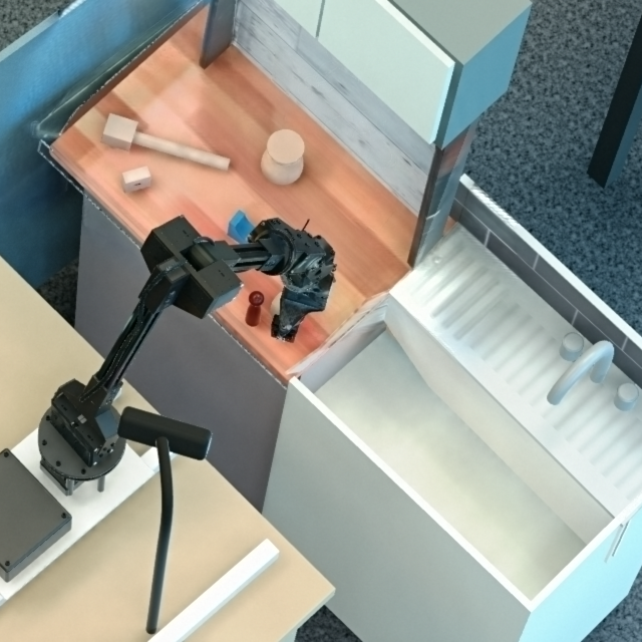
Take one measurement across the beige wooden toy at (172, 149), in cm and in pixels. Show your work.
Real size: about 14.2 cm
Edges: (104, 127), (227, 168)
Size in the image = sqrt((227 - 104)^2 + (168 - 127)^2) = 130 px
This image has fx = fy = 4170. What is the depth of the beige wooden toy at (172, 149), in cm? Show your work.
Distance = focal length * real size / size in the image = 4170 * 14.2 / 130 = 455.5 cm
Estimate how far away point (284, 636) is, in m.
4.349
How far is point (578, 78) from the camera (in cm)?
521.7
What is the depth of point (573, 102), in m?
5.204
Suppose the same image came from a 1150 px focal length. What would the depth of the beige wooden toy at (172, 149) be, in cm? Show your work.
Distance = focal length * real size / size in the image = 1150 * 14.2 / 130 = 125.6 cm
